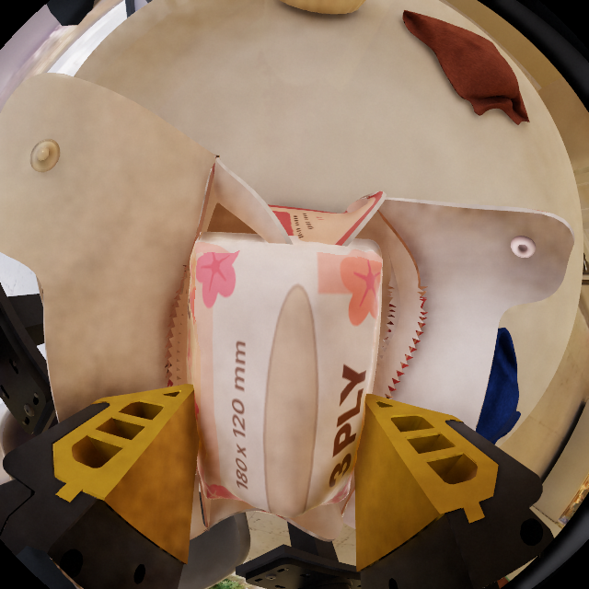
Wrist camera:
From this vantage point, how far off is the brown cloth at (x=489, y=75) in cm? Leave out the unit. 14.9
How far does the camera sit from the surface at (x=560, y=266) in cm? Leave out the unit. 6.5
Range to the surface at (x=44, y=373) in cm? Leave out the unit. 13.7
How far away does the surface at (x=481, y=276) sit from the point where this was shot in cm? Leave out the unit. 9.6
